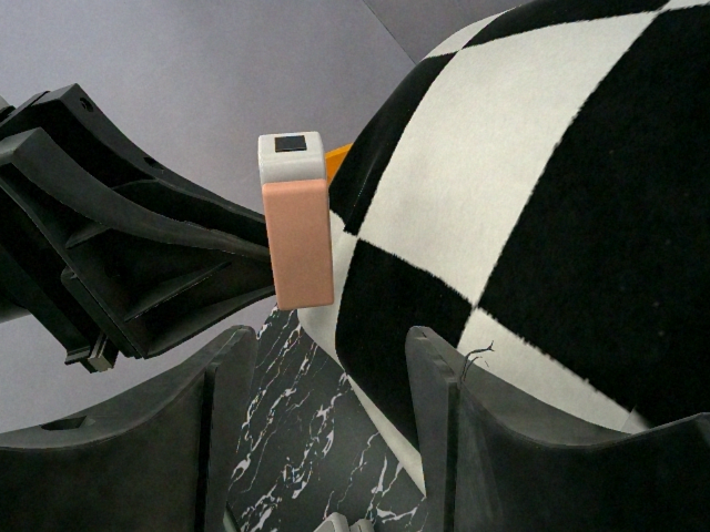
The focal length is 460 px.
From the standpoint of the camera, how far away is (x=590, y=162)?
18.8 centimetres

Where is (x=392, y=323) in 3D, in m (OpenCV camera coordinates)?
(0.024, 0.037, 0.295)

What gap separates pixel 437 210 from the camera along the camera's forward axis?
0.861ft

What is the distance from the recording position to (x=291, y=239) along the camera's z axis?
0.565 ft

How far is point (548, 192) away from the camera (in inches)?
7.93

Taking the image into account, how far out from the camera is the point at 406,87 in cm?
37.6

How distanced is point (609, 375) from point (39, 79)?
69.7 cm

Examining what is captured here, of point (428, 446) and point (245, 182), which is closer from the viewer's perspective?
point (428, 446)

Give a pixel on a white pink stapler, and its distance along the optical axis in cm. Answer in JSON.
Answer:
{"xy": [288, 177], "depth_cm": 17.0}

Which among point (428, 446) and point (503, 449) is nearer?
point (503, 449)

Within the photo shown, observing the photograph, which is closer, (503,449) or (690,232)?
(503,449)

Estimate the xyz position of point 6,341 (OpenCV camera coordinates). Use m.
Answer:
(-0.463, 0.101, 0.599)

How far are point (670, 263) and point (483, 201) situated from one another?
99mm

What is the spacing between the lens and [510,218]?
21.5cm

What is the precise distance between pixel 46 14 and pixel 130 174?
0.544 m

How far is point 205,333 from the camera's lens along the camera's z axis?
739 mm

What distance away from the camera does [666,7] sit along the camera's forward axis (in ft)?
0.658

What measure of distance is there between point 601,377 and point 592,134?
3.95 inches
